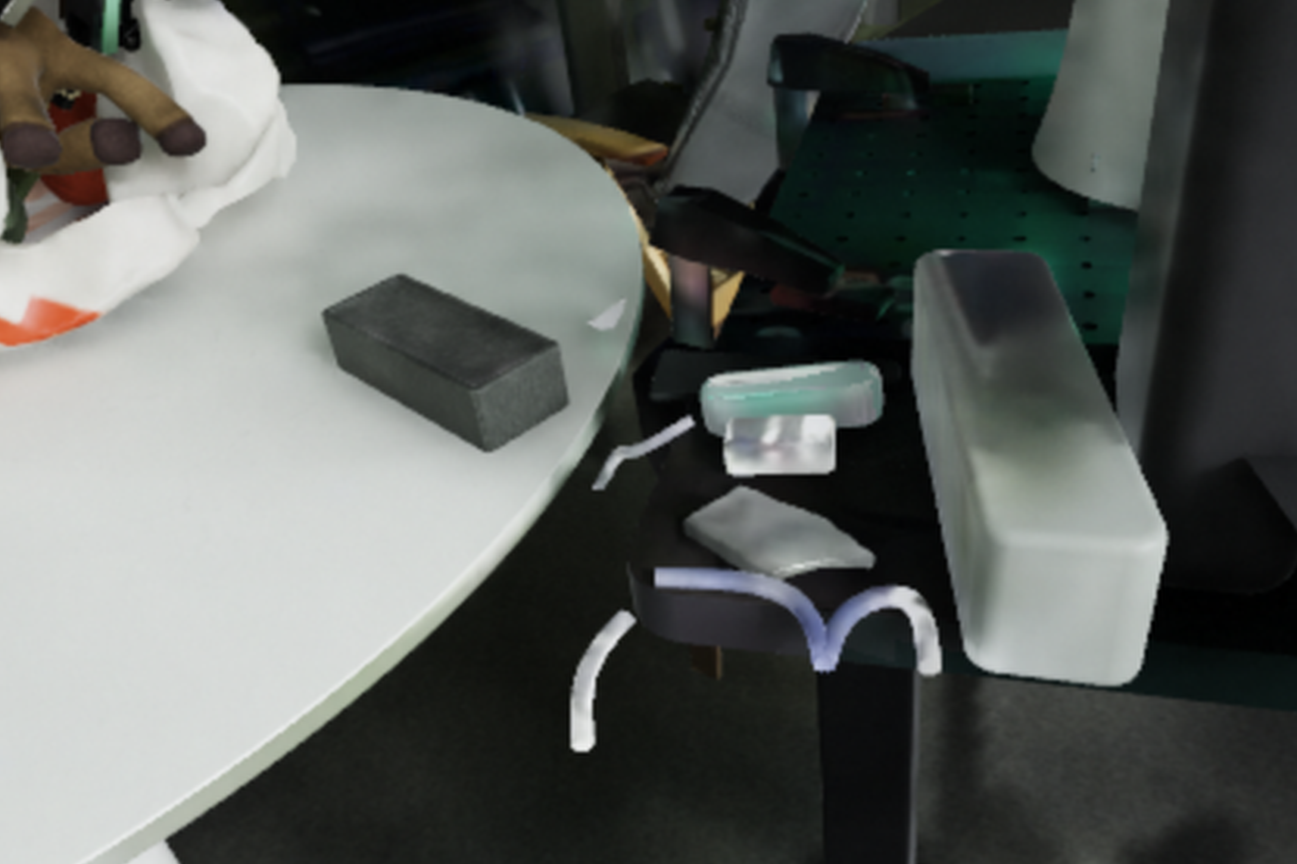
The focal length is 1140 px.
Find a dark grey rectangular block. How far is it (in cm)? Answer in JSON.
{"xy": [413, 357], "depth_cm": 49.2}
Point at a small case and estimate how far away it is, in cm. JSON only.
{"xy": [824, 394], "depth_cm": 41.0}
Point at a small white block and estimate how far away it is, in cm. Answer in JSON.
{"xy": [756, 441], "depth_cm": 39.5}
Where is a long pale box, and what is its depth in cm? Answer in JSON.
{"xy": [1089, 531], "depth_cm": 28.1}
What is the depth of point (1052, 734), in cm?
162.2
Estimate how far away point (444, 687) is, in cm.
187.0
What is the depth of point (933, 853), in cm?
149.9
